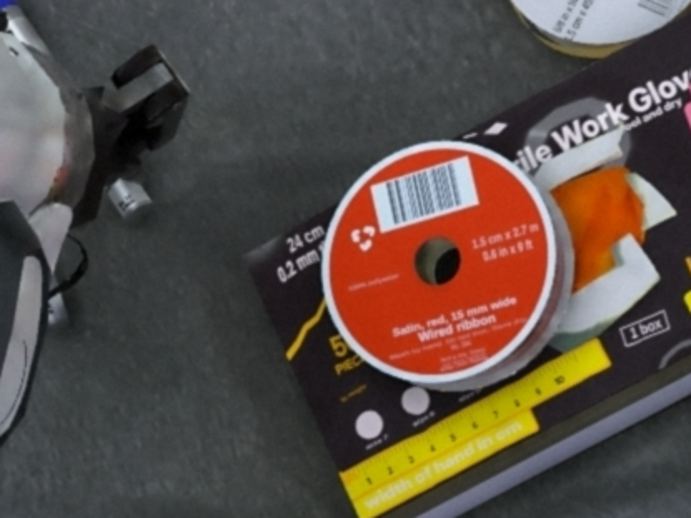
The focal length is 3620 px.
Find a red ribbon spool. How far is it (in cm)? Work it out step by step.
Position in the image: (412, 220)
Opposite edges: (336, 210), (560, 322)
Span in pixels = sqrt((560 - 336)^2 + (322 - 210)^2) = 250 px
Physical span ≈ 10.3 cm
Depth = focal length * physical span / span in pixels = 3620 * 10.3 / 250 = 149.1 cm
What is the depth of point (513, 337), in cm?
145.3
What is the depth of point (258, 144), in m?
1.604
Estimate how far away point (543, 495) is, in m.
1.524
